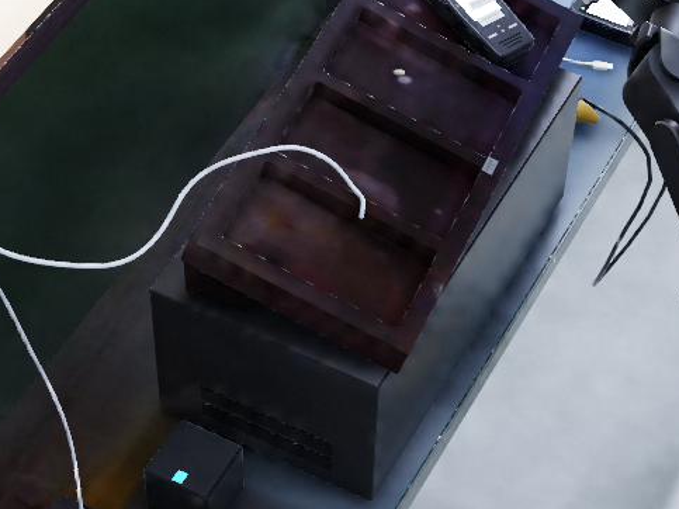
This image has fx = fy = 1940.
Which one is closer up, the white cable located at 286,146 or pixel 173,249? Answer in JSON.
Answer: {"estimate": "white cable located at 286,146"}
Could you check if the small black box located at 175,482 is closer to the camera than 10 feet? Answer in JSON.
Answer: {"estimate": true}
Distance between pixel 622,121 and the white cable located at 286,146 please
I need it in feet. Round it. Answer in JSON.
Answer: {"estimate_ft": 2}
How much distance separates the camera from pixel 364,78 (feet)? Round it. Answer in JSON.
Answer: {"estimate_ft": 6}
